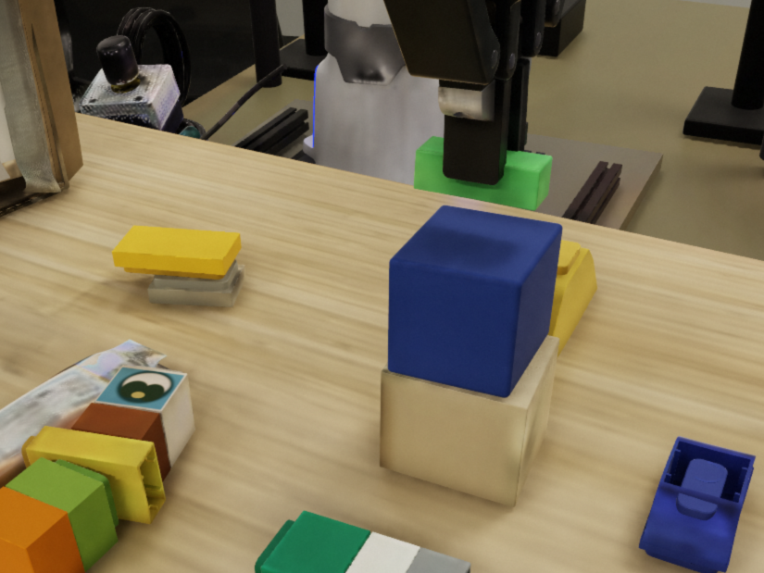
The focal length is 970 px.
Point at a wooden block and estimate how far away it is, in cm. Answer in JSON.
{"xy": [493, 452], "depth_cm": 39.1}
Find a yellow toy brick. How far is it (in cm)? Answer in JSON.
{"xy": [180, 248], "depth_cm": 53.1}
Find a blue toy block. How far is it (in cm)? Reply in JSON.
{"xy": [440, 298], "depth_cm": 36.2}
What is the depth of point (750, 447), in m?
0.43
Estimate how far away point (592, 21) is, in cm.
139.0
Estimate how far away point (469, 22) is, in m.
0.28
